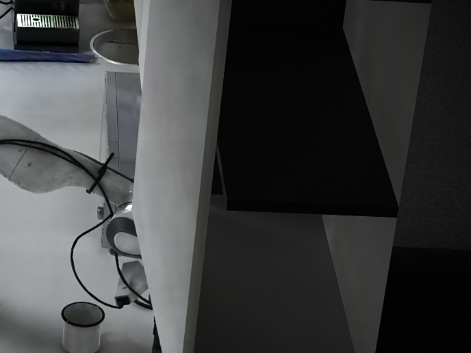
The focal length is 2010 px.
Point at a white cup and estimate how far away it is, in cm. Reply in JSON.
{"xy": [77, 322], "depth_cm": 430.6}
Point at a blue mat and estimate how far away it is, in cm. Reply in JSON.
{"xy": [50, 57], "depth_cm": 547.1}
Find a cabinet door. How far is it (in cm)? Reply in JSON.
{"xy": [183, 174], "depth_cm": 298.2}
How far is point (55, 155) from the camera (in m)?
3.980
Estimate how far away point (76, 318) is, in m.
4.300
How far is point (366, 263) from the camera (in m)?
3.092
